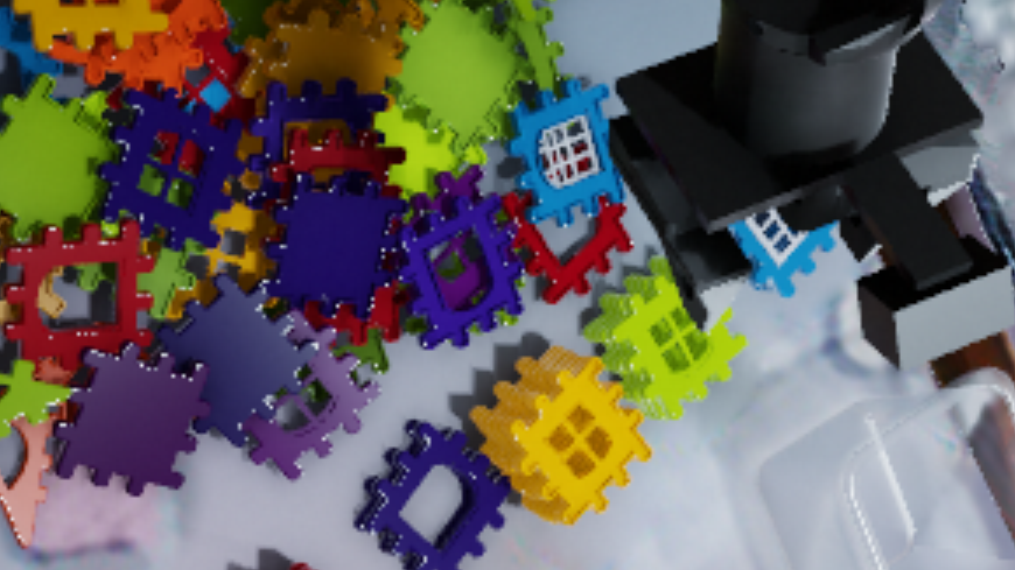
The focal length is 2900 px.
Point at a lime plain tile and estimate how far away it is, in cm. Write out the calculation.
Position in the image: (29, 183)
Endpoints: (6, 212), (83, 102)
Span in the image = sqrt((83 - 6)^2 + (212 - 102)^2) = 134 px
Physical span: about 4.8 cm
Depth = focal length * physical span / span in the image = 2900 * 4.8 / 134 = 103.9 cm
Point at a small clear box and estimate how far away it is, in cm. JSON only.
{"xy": [960, 459], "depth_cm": 123.6}
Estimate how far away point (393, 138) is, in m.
1.114
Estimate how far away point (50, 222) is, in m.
1.026
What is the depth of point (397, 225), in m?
1.101
